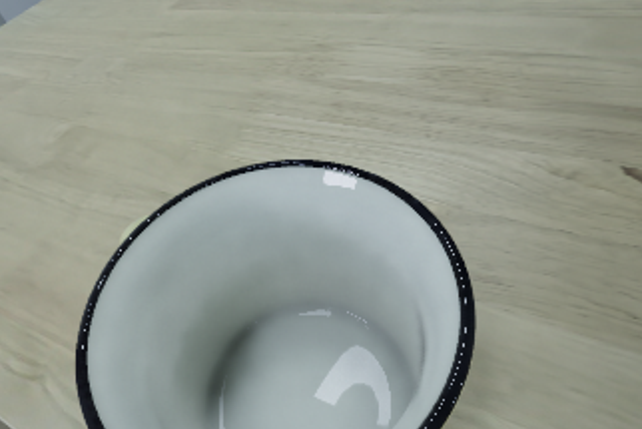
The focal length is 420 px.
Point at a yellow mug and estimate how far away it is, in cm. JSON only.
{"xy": [361, 356], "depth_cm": 16.5}
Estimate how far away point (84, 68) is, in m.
0.42
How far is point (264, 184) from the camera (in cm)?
13.3
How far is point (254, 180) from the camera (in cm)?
13.2
